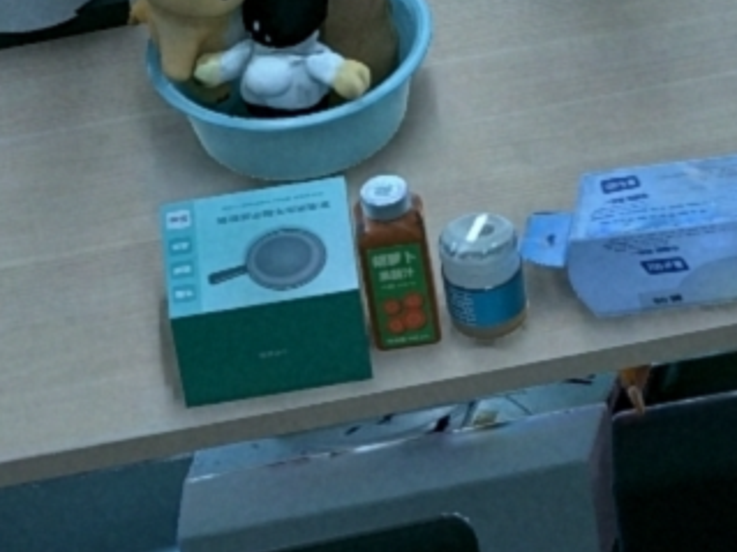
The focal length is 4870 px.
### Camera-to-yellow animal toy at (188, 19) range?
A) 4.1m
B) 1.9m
A) 4.1m

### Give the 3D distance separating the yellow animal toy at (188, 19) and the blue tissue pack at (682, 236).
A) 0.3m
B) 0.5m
B) 0.5m

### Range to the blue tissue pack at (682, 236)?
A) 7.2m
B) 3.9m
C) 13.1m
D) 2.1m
B) 3.9m

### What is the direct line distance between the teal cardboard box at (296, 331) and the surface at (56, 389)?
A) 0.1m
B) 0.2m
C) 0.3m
B) 0.2m

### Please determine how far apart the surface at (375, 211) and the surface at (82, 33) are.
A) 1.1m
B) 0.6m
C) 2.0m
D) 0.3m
B) 0.6m

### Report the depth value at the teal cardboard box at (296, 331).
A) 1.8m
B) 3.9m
B) 3.9m

